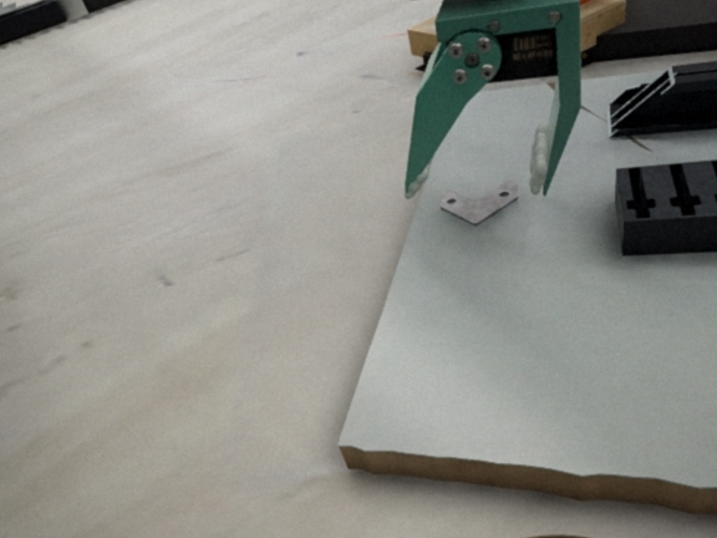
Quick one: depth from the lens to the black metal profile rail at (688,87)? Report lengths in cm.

29.3

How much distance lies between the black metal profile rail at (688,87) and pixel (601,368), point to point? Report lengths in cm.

15.4

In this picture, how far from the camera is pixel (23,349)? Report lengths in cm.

32.1

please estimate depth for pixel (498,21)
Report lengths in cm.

22.6

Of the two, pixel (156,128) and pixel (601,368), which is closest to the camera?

pixel (601,368)

